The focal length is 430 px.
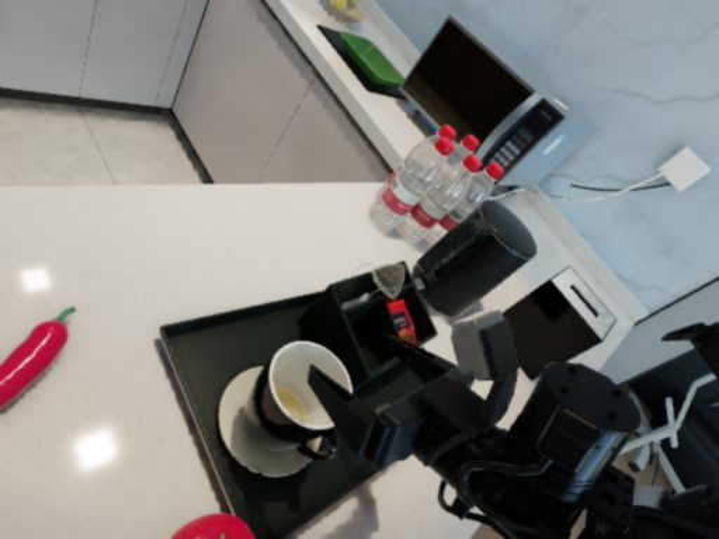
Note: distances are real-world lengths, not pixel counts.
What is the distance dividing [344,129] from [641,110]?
0.84 meters

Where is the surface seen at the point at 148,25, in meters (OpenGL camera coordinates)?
(-0.732, 0.844, -1.498)

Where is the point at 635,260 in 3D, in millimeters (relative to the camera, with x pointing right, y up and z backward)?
(822, 27, -1289)

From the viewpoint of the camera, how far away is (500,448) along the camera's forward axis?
0.30 meters

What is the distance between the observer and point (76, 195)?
0.51 metres

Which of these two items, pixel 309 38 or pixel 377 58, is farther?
pixel 377 58

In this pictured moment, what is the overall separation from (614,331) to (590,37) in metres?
0.86

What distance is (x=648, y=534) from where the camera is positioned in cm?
27.2

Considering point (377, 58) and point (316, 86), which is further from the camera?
point (377, 58)

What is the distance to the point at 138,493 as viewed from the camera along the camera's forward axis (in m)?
0.37

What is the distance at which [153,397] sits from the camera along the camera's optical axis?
420mm

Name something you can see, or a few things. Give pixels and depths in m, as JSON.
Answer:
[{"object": "water bottle", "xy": [414, 173], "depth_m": 0.743}, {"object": "black kettle", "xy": [454, 261], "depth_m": 0.713}, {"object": "red chili pepper", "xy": [35, 345], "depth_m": 0.366}, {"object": "tea bag", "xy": [386, 273], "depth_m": 0.540}]

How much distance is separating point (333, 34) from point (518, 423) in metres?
1.35

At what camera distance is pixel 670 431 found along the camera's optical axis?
145.2 centimetres

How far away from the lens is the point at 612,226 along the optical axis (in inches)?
51.73

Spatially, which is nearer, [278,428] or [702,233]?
[278,428]

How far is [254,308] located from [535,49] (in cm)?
132.6

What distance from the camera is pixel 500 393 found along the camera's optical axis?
0.970ft
